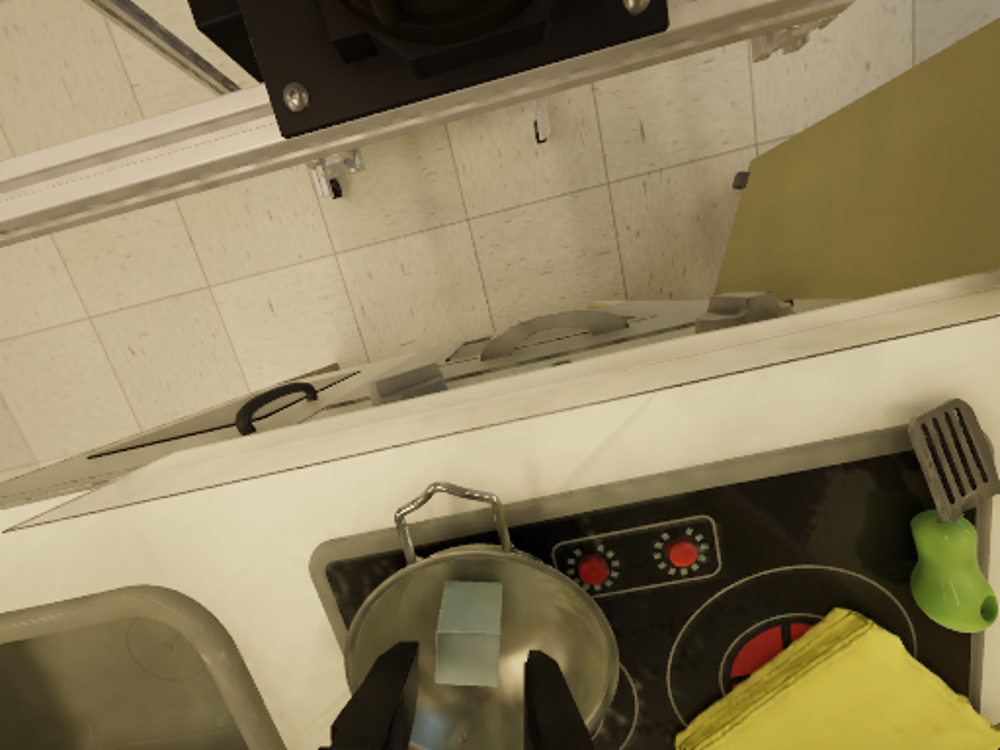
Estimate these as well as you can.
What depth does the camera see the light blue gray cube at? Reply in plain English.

The light blue gray cube has a depth from the camera of 0.138 meters.

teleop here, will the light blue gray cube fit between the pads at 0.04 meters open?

yes

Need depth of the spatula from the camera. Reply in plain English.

Measured from the camera, the spatula is 0.127 meters away.

